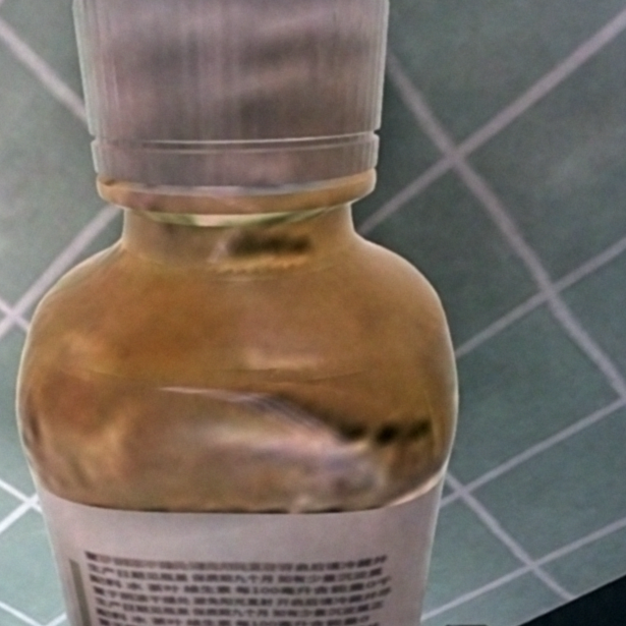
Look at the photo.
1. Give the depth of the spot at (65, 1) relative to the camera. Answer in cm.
Looks like 8.2 centimetres.
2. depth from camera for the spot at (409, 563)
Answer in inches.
It's 2.8 inches away.
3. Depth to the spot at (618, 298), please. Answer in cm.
Roughly 11.8 centimetres from the viewpoint.
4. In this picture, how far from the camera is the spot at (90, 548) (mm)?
The spot at (90, 548) sits about 62 millimetres away.
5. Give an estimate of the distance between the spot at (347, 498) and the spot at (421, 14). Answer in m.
Looks like 0.083 metres.
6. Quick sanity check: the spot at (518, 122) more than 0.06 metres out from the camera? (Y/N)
Y
